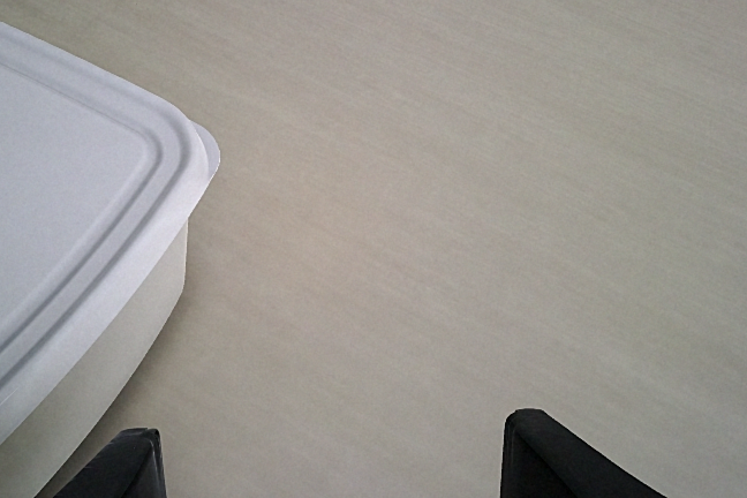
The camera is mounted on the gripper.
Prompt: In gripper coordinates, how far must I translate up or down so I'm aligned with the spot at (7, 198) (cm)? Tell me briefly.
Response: Move the gripper 2.4 cm up.

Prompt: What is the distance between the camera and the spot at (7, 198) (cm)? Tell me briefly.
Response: Its depth is about 19.1 cm.

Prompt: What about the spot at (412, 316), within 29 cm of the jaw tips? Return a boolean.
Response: true

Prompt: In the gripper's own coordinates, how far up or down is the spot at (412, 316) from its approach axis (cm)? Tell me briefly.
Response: Move the gripper 3.2 cm down.

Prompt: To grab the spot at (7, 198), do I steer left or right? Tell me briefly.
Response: Left.

